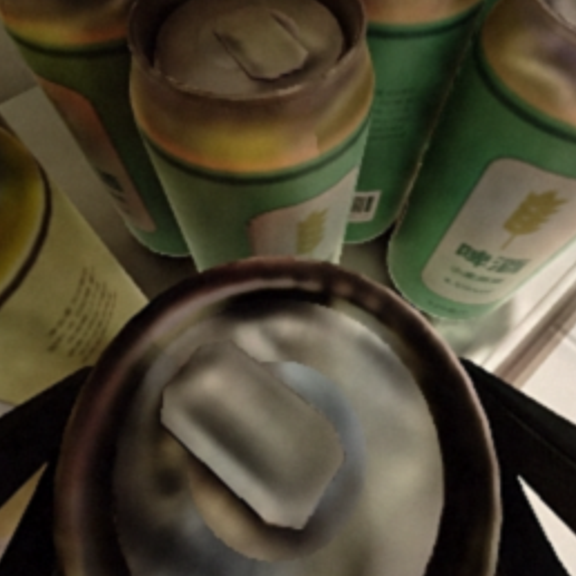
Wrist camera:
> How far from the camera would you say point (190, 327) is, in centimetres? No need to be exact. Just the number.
7
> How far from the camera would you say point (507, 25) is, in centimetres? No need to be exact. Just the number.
10
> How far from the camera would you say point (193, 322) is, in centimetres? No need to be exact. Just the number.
7
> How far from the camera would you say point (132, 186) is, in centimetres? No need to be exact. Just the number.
17
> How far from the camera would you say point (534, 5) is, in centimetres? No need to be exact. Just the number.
9
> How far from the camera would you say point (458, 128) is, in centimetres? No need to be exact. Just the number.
13
